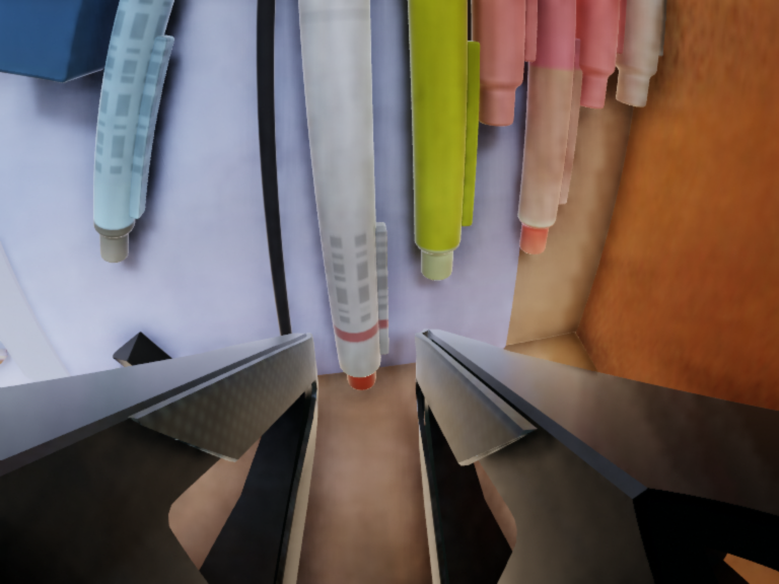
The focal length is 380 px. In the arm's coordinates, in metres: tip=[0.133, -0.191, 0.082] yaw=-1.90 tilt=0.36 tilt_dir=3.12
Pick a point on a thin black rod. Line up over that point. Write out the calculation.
Thin black rod: pixel (280, 292)
Spot straight below the gripper: (367, 341)
Error right in the picture ≈ -0.018 m
Error up in the picture ≈ 0.011 m
Picture right, in the arm's axes = (cos(yaw), sin(yaw)) = (cos(-1.90), sin(-1.90)) = (-0.323, -0.946)
Picture up, in the arm's axes = (-sin(yaw), cos(yaw)) = (0.946, -0.323)
Move = error right · picture right + error up · picture up = -0.018 · (-0.323, -0.946) + 0.011 · (0.946, -0.323) = (0.016, 0.013) m
Target = tip + move = (0.133, -0.191) + (0.016, 0.013) = (0.149, -0.178) m
Length of the move = √(0.016² + 0.013²) = 0.021 m
Lined up before the move (within 0.02 m)? 0.021 ≥ 0.02, so no
